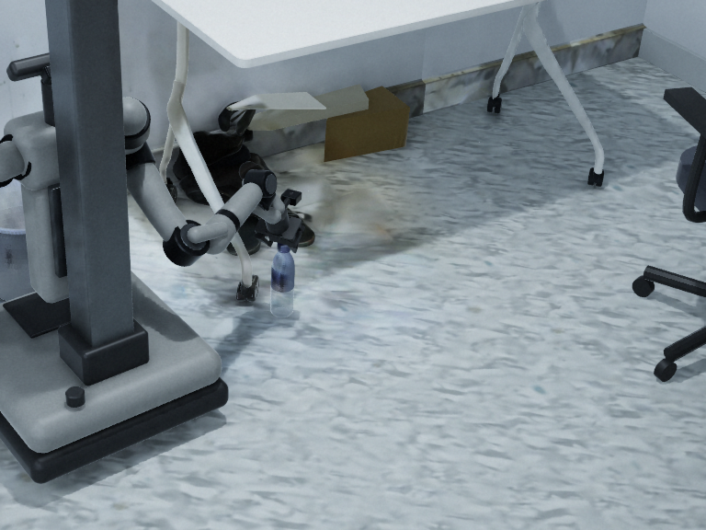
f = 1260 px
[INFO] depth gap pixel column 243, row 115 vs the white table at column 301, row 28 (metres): 0.80
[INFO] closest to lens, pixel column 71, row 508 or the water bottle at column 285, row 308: pixel column 71, row 508
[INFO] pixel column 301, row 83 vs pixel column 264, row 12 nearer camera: pixel column 264, row 12
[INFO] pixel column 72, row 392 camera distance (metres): 2.64
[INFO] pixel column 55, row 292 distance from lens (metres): 2.72
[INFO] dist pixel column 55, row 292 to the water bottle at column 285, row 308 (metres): 0.72
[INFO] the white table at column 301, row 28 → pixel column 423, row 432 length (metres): 0.99
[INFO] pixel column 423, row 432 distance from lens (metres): 2.94
